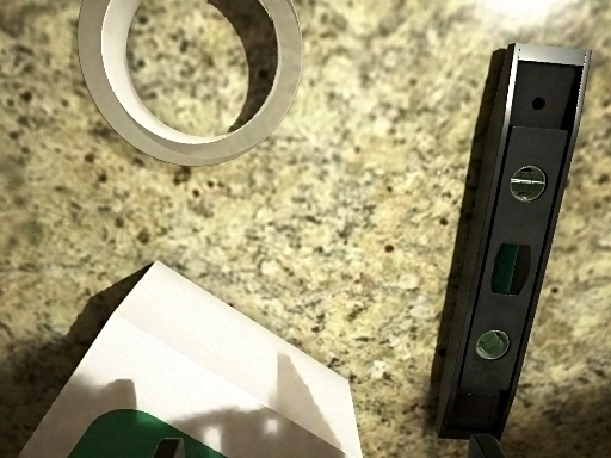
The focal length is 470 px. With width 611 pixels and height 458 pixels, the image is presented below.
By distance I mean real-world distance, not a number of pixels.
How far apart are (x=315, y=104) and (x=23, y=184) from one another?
161 mm

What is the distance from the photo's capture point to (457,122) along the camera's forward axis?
0.814 feet

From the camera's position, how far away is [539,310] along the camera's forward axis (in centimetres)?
27.9

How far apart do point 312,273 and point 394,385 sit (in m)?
0.090

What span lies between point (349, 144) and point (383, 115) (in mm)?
23

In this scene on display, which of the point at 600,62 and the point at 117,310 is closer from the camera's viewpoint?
the point at 117,310

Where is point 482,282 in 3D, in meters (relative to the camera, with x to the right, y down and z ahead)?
(0.096, 0.029, 0.256)

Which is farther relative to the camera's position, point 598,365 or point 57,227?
point 598,365

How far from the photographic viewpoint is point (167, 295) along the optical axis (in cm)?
24.0

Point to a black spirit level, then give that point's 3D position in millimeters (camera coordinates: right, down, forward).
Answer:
[536, 211], at (120, -9, 245)

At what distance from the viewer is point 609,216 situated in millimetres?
264

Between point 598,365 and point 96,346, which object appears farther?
point 598,365

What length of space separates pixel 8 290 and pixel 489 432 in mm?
294

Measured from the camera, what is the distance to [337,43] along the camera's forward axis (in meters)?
0.236

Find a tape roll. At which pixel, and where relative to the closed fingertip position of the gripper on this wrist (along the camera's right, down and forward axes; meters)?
(94, 37), offset (-0.098, -0.150, 0.048)

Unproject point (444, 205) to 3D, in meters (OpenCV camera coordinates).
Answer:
(0.077, -0.013, 0.260)

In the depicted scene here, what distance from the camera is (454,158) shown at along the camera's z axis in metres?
0.253

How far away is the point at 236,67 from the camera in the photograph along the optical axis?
23.8cm

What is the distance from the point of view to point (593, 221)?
265 mm
